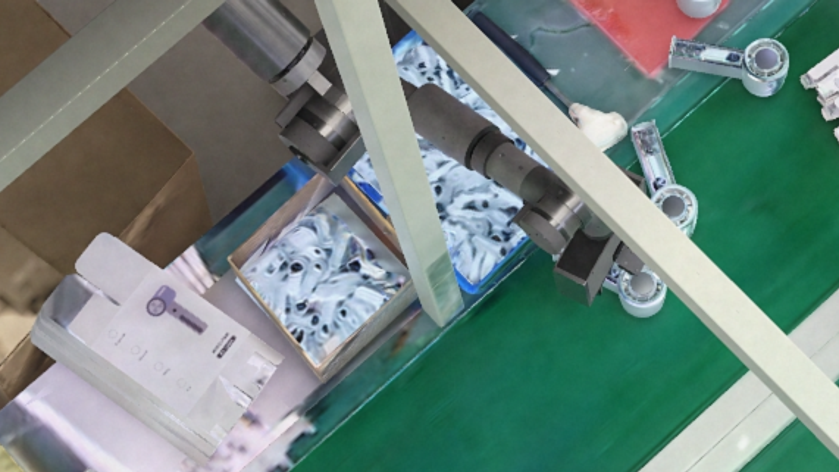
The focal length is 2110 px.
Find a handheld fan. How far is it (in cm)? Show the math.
Pixel: (764, 80)
Edges: (668, 64), (787, 68)
Apparent size = sqrt((787 - 668)^2 + (68 - 64)^2) = 119 px
Physical size ≈ 15.6 cm
Depth = focal length * physical size / apparent size = 2110 * 15.6 / 119 = 276.6 cm
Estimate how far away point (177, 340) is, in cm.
263.7
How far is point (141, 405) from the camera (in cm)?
265.1
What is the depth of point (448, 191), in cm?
268.2
